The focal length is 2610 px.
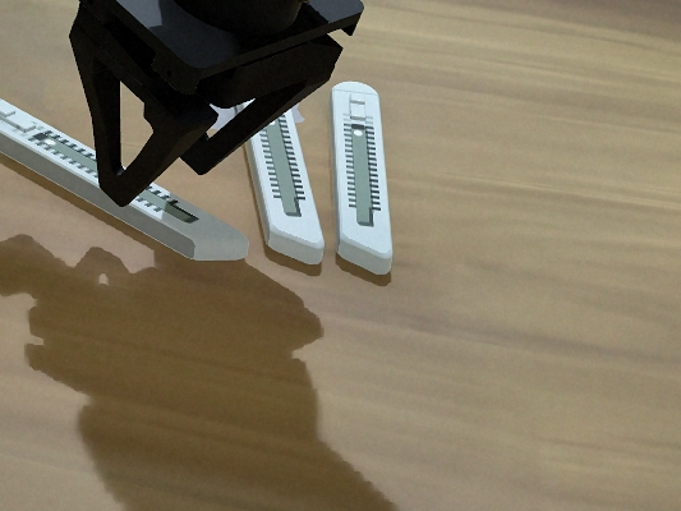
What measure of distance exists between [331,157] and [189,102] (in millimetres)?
157

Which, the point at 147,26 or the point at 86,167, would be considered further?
the point at 86,167

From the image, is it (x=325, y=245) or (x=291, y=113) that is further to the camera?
(x=291, y=113)

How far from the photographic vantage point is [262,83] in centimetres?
101.6

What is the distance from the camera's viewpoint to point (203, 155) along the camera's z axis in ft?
3.560

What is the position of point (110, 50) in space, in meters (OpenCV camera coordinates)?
(-0.088, -0.079, 1.003)

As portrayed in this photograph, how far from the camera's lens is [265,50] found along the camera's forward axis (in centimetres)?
99.8

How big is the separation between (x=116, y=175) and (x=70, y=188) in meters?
0.050

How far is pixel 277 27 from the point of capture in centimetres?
100.2

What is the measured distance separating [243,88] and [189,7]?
3.8 cm

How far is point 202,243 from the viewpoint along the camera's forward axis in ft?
3.470

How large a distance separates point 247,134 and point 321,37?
0.054 meters

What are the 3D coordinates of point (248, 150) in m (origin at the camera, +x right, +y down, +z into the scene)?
(-0.040, -0.046, 1.139)

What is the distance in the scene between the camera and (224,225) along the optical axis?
1071 millimetres

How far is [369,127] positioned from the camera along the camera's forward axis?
1.164m

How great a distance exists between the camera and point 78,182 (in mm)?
1088

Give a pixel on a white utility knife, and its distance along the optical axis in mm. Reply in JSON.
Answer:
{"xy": [72, 159], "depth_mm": 1099}

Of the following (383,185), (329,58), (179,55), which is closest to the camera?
(179,55)
